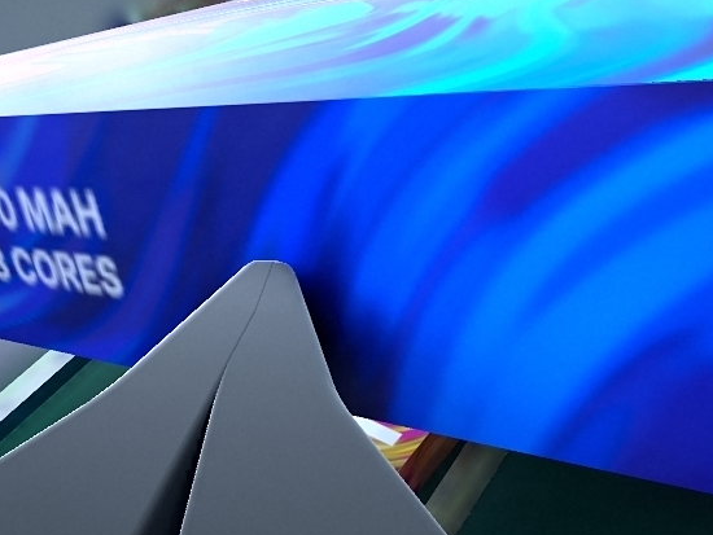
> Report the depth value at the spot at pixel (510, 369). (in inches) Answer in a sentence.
The estimated depth of the spot at pixel (510, 369) from the camera is 2.9 inches.
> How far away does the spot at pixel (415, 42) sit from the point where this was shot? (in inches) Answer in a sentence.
The distance from the camera to the spot at pixel (415, 42) is 3.9 inches.
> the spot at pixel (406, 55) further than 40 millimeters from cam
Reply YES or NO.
YES.
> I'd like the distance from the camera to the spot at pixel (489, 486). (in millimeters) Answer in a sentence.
The estimated depth of the spot at pixel (489, 486) from the camera is 542 millimeters.
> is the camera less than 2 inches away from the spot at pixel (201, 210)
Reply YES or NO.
NO.
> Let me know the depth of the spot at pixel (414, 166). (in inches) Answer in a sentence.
The distance from the camera to the spot at pixel (414, 166) is 2.8 inches.
